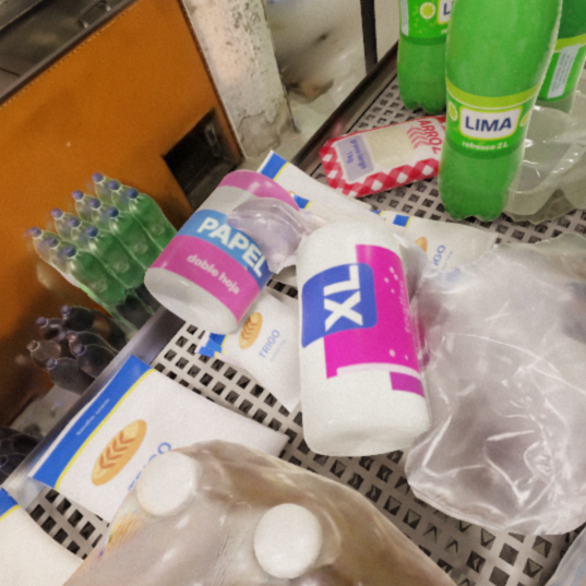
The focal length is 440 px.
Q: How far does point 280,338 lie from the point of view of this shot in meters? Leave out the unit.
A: 0.431
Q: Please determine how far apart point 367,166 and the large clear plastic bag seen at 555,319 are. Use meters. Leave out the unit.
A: 0.345
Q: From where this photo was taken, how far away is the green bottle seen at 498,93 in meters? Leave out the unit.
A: 0.418
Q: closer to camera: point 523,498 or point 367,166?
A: point 523,498
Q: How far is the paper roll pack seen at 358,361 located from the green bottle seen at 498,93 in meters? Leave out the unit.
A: 0.301
